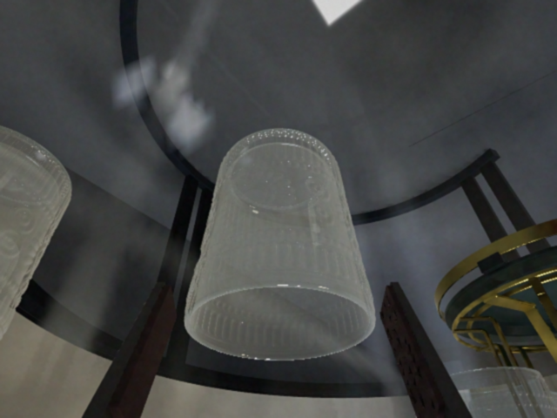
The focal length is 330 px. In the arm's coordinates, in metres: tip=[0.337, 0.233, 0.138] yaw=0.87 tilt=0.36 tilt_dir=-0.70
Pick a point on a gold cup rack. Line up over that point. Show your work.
Gold cup rack: at (471, 313)
Spot straight below the gripper: (277, 185)
Offset right in the image: about 0.186 m
Offset up in the image: about -0.163 m
Image right, in the arm's axes = (cos(yaw), sin(yaw)) = (cos(0.87), sin(0.87)) = (0.645, 0.764)
Image up, in the arm's axes = (-sin(yaw), cos(yaw)) = (-0.764, 0.645)
Move = offset right * image right + offset up * image up = 0.186 * (0.645, 0.764) + (-0.163) * (-0.764, 0.645) = (0.245, 0.037) m
Target = tip + move = (0.337, 0.233) + (0.245, 0.037) = (0.582, 0.270) m
Length of the move = sqrt(0.245^2 + 0.037^2) = 0.248 m
Lined up before moving (within 0.02 m)? 0.248 >= 0.02, so no
